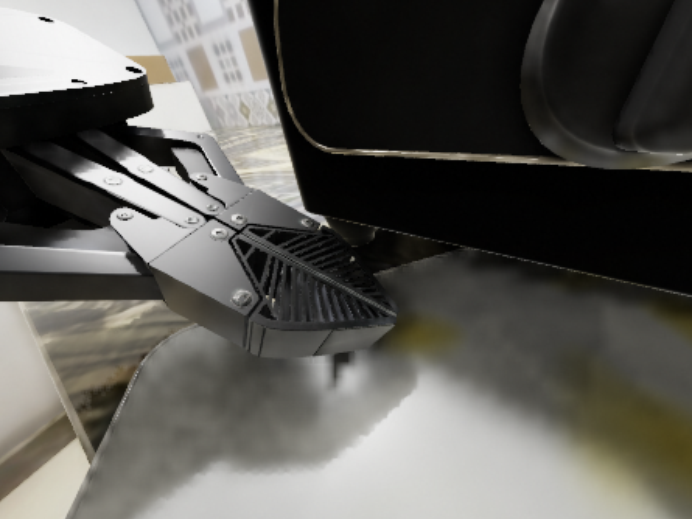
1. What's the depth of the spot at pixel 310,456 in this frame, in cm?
7.1 centimeters
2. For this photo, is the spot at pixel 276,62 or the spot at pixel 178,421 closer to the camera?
the spot at pixel 178,421
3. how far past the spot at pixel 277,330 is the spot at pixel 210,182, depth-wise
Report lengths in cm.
2.8 centimeters
